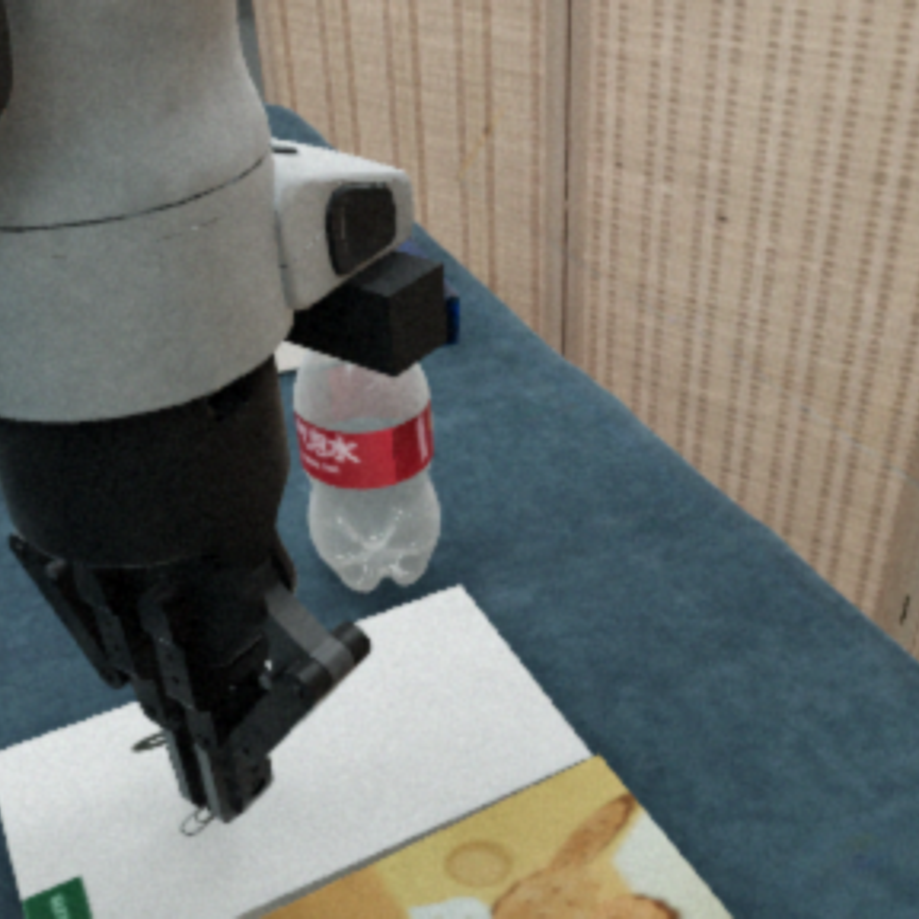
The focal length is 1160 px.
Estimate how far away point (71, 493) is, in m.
0.28
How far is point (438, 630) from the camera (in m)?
0.48
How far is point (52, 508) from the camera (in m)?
0.28
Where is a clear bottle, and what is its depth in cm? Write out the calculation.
Location: (378, 531)
Endpoints: (303, 472), (430, 461)
Size in pixels = sqrt((430 - 303)^2 + (472 - 461)^2) = 127 px
True size ≈ 5.5 cm
Distance from the camera = focal length * true size / size in pixels = 1160 * 5.5 / 127 = 50.2 cm
